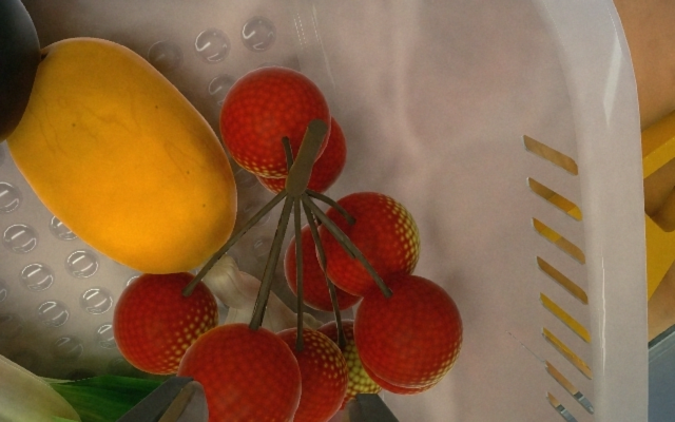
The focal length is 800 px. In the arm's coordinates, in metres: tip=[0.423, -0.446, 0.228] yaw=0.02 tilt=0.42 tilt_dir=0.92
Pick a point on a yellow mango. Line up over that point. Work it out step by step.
Yellow mango: at (171, 198)
Spot straight below the gripper: (184, 114)
Gap right in the image ≈ -0.007 m
Gap up in the image ≈ -0.022 m
Image right, in the arm's axes = (cos(yaw), sin(yaw)) = (cos(0.02), sin(0.02)) = (1.000, 0.020)
Image up, in the arm's axes = (-sin(yaw), cos(yaw)) = (-0.020, 1.000)
Move = gap right × image right + gap up × image up = -0.007 × (1.000, 0.020) + (-0.022) × (-0.020, 1.000) = (-0.007, -0.022) m
Goal = tip + move = (0.423, -0.446) + (-0.007, -0.022) = (0.416, -0.468) m
Distance to move = √((-0.007)² + (-0.022)²) = 0.023 m
Lined up before moving (within 0.02 m)? 0.023 ≥ 0.02, so no
